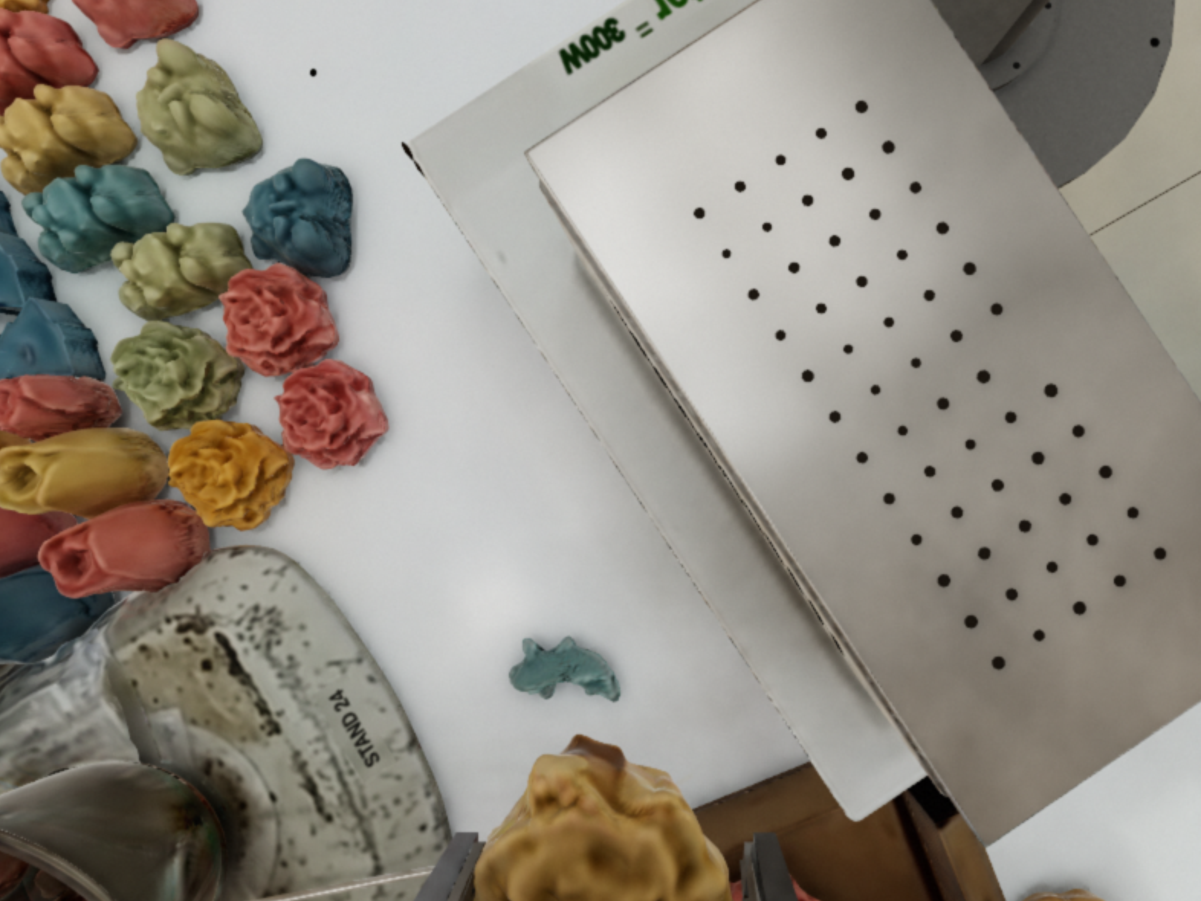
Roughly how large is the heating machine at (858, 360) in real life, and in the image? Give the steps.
Physical span ≈ 24.1 cm
Endpoints: (620, 3), (1122, 755)
Span in the image = √((1122 - 620)² + (755 - 3)²) = 904 px
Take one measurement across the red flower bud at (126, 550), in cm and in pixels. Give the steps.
Physical span ≈ 3.8 cm
Endpoints: (108, 511), (144, 590)
Span in the image = √((144 - 108)² + (590 - 511)²) = 87 px
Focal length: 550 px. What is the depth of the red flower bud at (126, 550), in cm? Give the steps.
Depth = focal length · physical span / span in the image = 550 · 3.8 / 87 = 24.0 cm
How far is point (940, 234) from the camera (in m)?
0.11
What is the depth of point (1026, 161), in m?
0.12
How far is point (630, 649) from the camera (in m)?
0.26
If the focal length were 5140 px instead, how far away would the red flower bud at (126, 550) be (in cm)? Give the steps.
Depth = focal length · physical span / span in the image = 5140 · 3.8 / 87 = 224.5 cm
